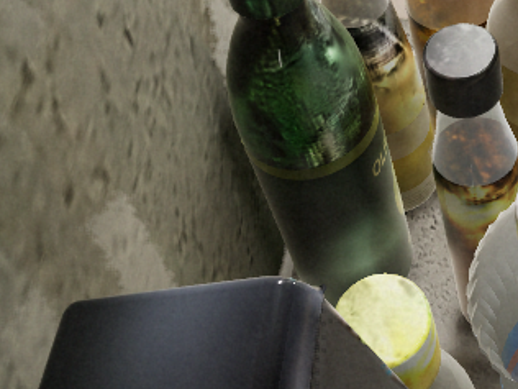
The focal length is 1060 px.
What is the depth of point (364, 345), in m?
0.207
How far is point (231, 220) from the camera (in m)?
0.487
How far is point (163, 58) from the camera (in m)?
0.411
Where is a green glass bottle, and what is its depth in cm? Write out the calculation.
Location: (281, 89)
Opposite edges: (242, 142), (373, 89)
Size in pixels = √((373 − 242)² + (142 − 89)²) = 141 px
Actual size ≈ 6.2 cm
Depth = focal length × actual size ÷ size in pixels = 1060 × 6.2 ÷ 141 = 46.6 cm
